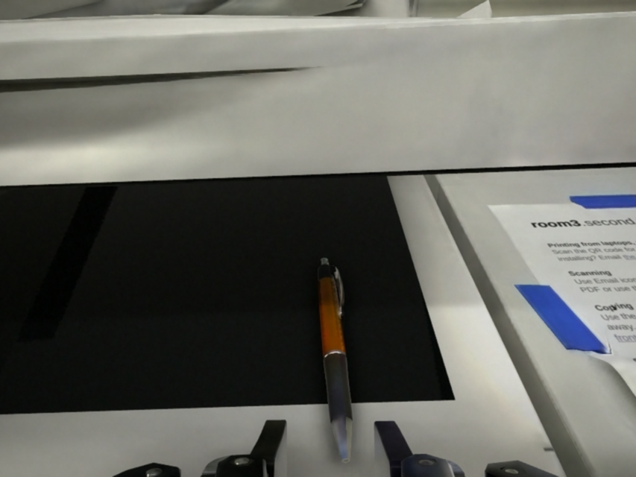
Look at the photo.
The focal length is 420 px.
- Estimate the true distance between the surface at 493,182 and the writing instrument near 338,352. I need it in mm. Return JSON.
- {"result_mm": 286}
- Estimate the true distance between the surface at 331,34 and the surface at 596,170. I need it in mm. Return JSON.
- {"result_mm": 448}
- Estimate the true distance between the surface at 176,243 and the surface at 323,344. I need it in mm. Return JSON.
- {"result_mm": 163}
